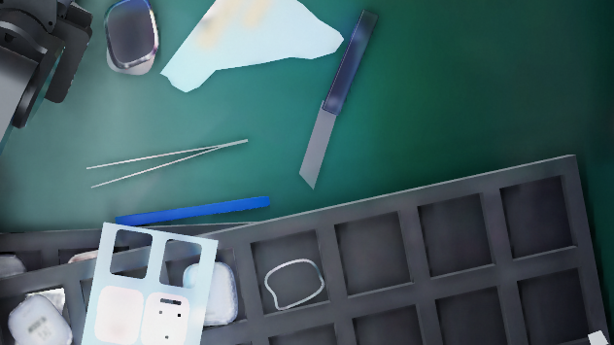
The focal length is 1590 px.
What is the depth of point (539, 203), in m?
1.324
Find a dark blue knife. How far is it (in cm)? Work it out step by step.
Pixel: (331, 99)
Endpoints: (304, 179), (369, 10)
Size in the image = √((369 - 304)² + (179 - 10)²) = 181 px
True size ≈ 15.2 cm
Distance = focal length × true size / size in the image = 1590 × 15.2 / 181 = 133.5 cm
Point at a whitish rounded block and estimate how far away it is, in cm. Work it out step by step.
Pixel: (224, 306)
Endpoints: (219, 324), (229, 267)
Size in the image = √((229 - 219)² + (324 - 267)²) = 58 px
True size ≈ 4.7 cm
Distance = focal length × true size / size in the image = 1590 × 4.7 / 58 = 128.8 cm
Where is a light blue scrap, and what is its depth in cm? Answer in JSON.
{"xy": [244, 32], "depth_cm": 132.8}
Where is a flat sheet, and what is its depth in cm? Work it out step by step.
Pixel: (119, 304)
Endpoints: (92, 282), (206, 302)
Size in the image = √((206 - 92)² + (302 - 282)²) = 116 px
True size ≈ 9.4 cm
Distance = focal length × true size / size in the image = 1590 × 9.4 / 116 = 128.8 cm
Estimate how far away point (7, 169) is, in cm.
131.4
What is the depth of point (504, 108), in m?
1.346
